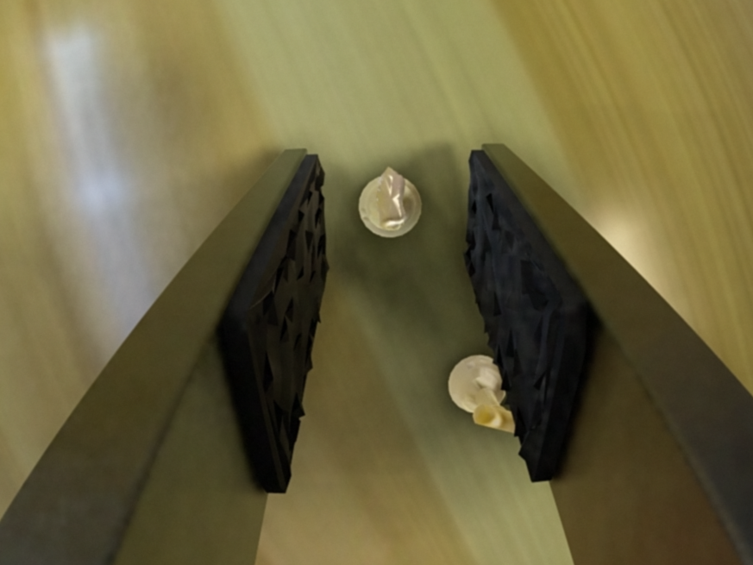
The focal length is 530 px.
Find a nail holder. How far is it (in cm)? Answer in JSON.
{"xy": [379, 209], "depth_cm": 8.1}
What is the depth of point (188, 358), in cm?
3.4
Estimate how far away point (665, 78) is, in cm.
10.5
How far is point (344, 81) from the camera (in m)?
0.103
